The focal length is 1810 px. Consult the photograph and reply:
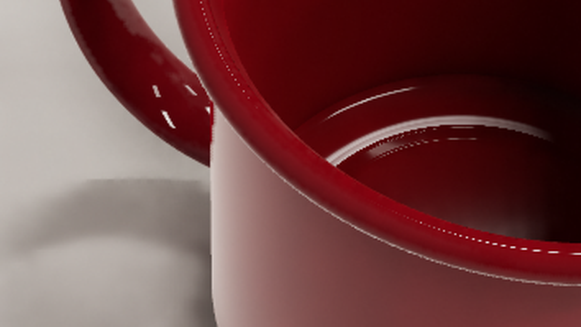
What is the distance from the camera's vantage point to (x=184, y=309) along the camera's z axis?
1.009 feet

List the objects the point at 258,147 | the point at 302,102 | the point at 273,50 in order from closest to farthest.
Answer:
the point at 258,147 → the point at 273,50 → the point at 302,102

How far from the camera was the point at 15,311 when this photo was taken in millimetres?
306

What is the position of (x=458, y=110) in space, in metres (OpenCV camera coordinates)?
(0.030, -0.010, 0.330)

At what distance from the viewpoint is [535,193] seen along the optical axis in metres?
0.319

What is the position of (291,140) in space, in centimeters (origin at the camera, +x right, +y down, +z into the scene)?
(0.0, -0.3, 21.9)

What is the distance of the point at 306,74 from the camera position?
0.312 meters

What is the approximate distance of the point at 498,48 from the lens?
0.325 metres

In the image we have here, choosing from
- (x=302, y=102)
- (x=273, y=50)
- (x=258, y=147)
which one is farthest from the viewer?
(x=302, y=102)

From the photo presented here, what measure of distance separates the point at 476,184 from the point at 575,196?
0.056ft

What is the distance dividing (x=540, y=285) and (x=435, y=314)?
0.017 m

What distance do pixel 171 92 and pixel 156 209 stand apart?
2.3cm

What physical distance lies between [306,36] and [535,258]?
101 mm

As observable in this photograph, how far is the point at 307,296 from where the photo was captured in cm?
24.8

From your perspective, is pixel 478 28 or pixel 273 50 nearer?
pixel 273 50

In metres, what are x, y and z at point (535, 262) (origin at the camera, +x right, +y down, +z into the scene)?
(0.028, 0.011, 0.210)

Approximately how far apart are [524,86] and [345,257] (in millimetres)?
108

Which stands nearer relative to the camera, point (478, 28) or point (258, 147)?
point (258, 147)

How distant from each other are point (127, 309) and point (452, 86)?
0.240 ft

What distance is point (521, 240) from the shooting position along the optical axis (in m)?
0.212

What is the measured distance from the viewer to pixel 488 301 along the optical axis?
227 millimetres

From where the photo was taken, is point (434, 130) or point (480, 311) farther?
point (434, 130)

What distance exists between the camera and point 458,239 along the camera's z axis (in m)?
0.211
